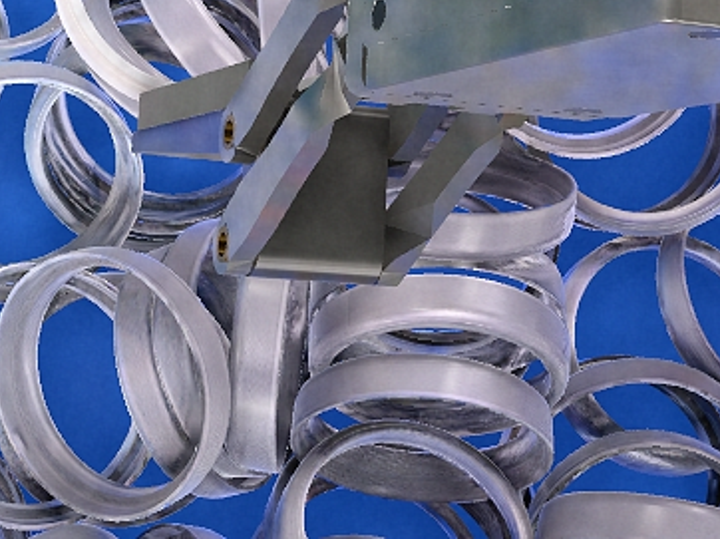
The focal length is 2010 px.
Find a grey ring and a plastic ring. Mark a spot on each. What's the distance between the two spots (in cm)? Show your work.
Grey ring: at (16, 366), depth ≈ 45.5 cm
Plastic ring: at (126, 72), depth ≈ 39.9 cm
Offset in the image plane ≈ 7.3 cm
Depth offset = 45.5 - 39.9 = 5.6 cm
Straight-line distance = sqrt(offset in the image plane^2 + depth offset^2) = sqrt(7.3^2 + 5.6^2) = 9.2 cm
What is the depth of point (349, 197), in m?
0.332
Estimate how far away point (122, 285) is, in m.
0.454
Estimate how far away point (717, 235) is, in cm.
51.0
